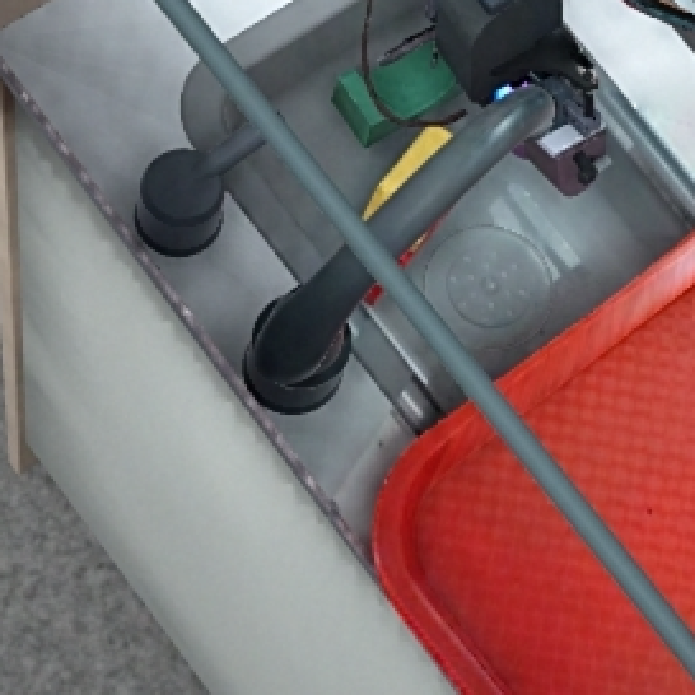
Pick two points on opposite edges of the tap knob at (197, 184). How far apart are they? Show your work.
Actual size ~ 3.5 cm
Edges: (150, 161), (224, 197)
Size in pixels = sqrt((224 - 150)**2 + (197 - 161)**2) = 82 px
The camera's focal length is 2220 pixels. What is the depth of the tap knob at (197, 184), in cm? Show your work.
Depth = focal length * actual size / size in pixels = 2220 * 3.5 / 82 = 94.8 cm
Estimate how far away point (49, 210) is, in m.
1.109
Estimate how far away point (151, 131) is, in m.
0.999
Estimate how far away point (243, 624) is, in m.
1.305
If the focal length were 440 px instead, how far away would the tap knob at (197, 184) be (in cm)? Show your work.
Depth = focal length * actual size / size in pixels = 440 * 3.5 / 82 = 18.8 cm
